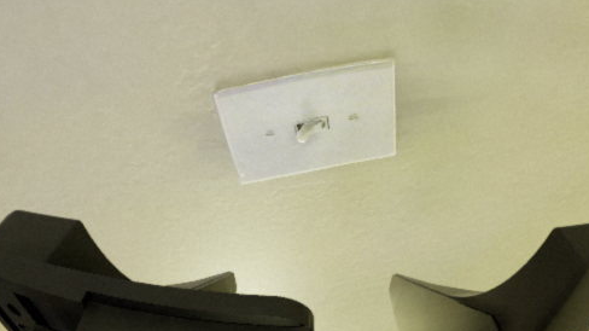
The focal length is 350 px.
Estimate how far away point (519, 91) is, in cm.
26.6
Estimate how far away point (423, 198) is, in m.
0.313
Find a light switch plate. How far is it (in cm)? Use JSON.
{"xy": [362, 134], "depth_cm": 25.8}
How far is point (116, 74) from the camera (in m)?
0.200
